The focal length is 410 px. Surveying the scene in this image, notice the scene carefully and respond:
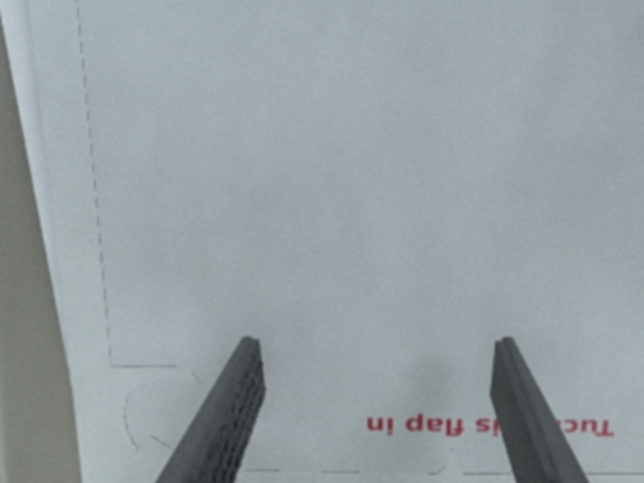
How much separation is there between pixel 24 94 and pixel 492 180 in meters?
0.21

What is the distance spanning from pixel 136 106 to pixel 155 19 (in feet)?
0.12

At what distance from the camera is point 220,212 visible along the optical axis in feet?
0.63

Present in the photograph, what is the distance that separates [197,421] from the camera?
122mm

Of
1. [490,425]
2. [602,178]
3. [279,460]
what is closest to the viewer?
[602,178]

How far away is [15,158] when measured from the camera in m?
0.23

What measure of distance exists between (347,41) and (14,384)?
0.25 metres

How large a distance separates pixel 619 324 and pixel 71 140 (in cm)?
25.7

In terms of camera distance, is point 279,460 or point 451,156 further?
point 279,460

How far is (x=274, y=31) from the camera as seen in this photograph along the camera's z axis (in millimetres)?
166

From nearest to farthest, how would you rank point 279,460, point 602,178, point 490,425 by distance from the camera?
point 602,178 < point 490,425 < point 279,460

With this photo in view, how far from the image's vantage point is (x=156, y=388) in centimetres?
21.8

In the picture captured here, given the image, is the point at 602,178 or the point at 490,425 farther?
the point at 490,425

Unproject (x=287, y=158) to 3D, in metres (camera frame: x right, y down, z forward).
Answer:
(-0.012, -0.038, 0.180)

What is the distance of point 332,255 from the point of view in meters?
0.19

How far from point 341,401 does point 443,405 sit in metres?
0.05

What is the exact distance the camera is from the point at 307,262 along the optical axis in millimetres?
191

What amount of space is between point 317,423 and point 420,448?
0.167ft

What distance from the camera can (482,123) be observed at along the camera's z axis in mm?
162

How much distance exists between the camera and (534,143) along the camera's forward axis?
0.16 metres

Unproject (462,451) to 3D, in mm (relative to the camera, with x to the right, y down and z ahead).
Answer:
(71, 100, 200)

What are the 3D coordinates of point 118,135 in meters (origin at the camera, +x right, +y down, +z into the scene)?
(-0.083, -0.048, 0.189)

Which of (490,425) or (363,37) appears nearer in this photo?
(363,37)
